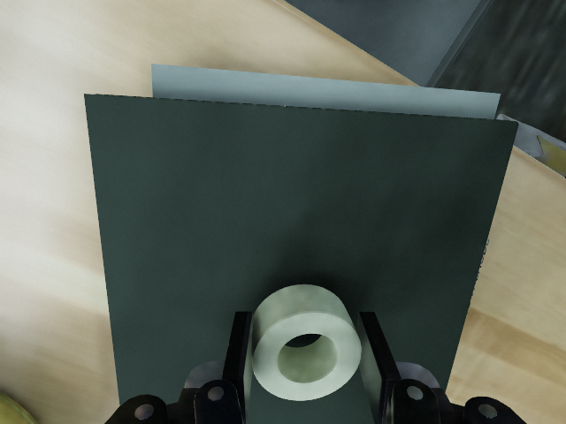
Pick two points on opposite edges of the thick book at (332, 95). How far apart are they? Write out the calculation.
Real size ≈ 14.4 cm
Opposite edges: (152, 80), (496, 109)
Size in the image = √((496 - 152)² + (109 - 80)²) = 345 px
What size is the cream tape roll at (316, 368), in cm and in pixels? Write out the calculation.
Real size ≈ 4.7 cm
Opposite edges: (306, 284), (306, 400)
Size in the image = 400 - 284 = 116 px
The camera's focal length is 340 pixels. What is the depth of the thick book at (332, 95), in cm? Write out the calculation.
Distance from the camera = focal length × real size / size in the image = 340 × 14.4 / 345 = 14.2 cm
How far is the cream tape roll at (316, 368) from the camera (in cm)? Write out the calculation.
Distance from the camera = focal length × real size / size in the image = 340 × 4.7 / 116 = 13.8 cm
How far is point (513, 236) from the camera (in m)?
0.212
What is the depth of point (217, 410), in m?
0.093
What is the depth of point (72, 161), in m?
0.178
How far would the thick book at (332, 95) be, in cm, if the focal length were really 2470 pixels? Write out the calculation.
Distance from the camera = focal length × real size / size in the image = 2470 × 14.4 / 345 = 103.1 cm
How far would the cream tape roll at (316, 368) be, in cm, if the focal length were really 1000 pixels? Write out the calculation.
Distance from the camera = focal length × real size / size in the image = 1000 × 4.7 / 116 = 40.5 cm
